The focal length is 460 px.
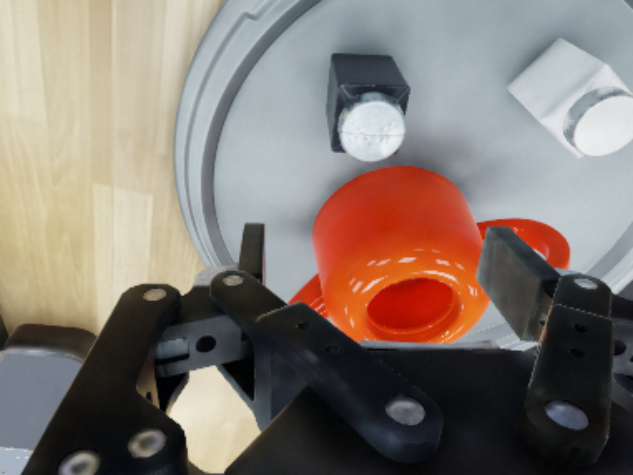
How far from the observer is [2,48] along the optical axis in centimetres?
25.5

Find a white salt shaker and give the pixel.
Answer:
(560, 98)

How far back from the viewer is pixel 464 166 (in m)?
0.31

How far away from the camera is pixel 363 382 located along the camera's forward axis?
0.257 ft

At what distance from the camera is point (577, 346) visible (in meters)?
0.09

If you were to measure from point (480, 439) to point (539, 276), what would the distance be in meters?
0.07

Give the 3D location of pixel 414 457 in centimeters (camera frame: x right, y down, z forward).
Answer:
(1.5, 3.3, 7.0)

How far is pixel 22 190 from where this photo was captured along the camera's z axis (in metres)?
0.31

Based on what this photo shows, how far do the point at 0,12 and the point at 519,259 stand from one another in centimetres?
28.3

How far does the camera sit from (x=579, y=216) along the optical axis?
339 mm

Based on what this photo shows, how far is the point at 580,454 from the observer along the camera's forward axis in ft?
0.23

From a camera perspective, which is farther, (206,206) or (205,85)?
(206,206)

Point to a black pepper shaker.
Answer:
(377, 82)

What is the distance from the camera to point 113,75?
0.27 meters

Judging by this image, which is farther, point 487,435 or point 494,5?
point 494,5

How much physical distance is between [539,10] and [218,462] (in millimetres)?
527

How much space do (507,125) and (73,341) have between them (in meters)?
0.36

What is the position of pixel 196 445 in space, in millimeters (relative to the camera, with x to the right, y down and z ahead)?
(-136, 237, 509)

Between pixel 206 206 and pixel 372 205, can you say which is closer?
pixel 372 205
